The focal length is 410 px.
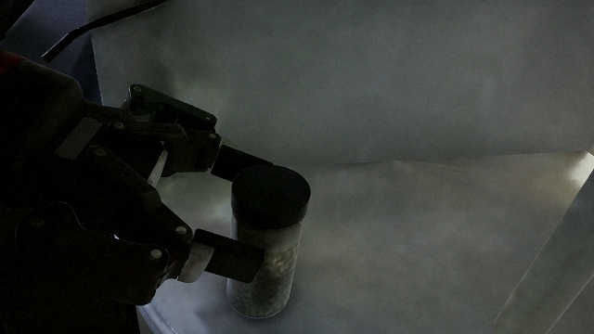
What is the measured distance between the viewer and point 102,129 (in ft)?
0.738

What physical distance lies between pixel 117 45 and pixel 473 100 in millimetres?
334

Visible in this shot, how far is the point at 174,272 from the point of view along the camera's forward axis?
0.191 metres

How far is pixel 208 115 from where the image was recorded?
276 millimetres

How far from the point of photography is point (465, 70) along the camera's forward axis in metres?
0.395

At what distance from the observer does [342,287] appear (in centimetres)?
29.3

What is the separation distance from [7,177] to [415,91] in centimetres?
33.0

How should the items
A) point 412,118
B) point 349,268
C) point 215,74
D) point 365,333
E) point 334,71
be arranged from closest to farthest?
point 365,333
point 349,268
point 215,74
point 334,71
point 412,118

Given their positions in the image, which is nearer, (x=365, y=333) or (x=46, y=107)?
(x=46, y=107)

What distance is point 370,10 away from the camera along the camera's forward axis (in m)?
0.336

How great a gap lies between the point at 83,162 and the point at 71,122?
0.098 ft

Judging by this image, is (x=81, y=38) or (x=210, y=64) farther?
(x=81, y=38)

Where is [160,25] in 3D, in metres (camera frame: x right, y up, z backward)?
(-0.100, 0.104, -0.301)

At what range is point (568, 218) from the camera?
22.0 centimetres

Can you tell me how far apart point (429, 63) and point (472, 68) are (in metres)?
0.050

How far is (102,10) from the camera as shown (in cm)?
28.6

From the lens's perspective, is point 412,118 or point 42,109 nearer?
point 42,109

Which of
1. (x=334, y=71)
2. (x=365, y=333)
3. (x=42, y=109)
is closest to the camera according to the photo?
(x=42, y=109)

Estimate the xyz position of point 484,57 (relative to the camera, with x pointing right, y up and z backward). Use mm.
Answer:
(179, 104, -392)

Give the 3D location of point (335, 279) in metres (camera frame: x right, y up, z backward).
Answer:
(0.028, -0.082, -0.297)

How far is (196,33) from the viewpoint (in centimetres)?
31.1

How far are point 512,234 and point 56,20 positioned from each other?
2.457 ft

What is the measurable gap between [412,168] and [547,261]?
0.207 m
